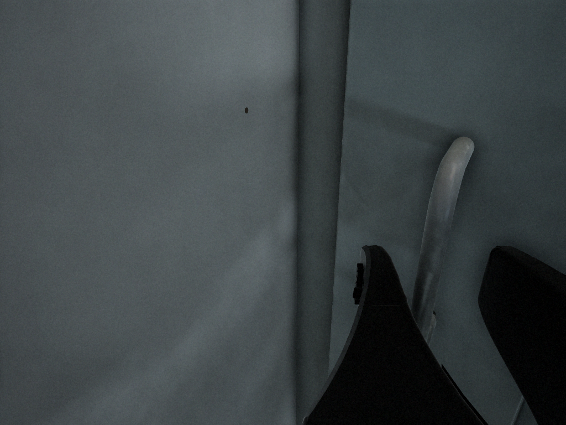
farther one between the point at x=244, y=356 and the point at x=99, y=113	point at x=244, y=356
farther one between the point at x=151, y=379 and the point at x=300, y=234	point at x=300, y=234
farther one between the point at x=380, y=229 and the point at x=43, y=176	point at x=380, y=229
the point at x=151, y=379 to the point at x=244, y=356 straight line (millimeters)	51
